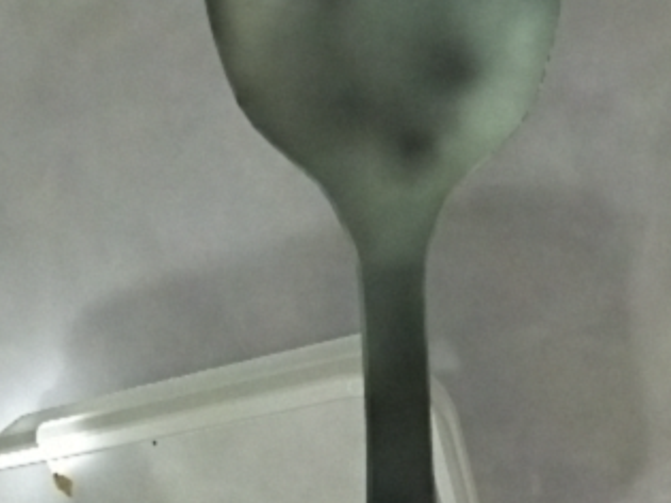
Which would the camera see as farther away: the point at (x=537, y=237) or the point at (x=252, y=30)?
the point at (x=537, y=237)
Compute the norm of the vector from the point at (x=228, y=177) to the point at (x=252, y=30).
9.5 centimetres
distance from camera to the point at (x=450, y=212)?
15.5 centimetres
